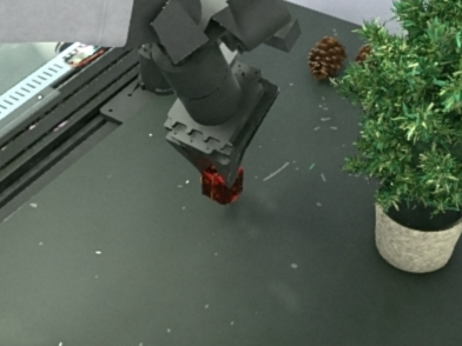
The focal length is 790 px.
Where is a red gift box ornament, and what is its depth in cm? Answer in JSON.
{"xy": [225, 197], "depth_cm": 85.5}
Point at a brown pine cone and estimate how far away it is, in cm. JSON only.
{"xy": [329, 65], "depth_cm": 104.3}
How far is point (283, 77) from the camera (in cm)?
107.7
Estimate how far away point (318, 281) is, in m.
0.817
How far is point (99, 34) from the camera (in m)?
0.623
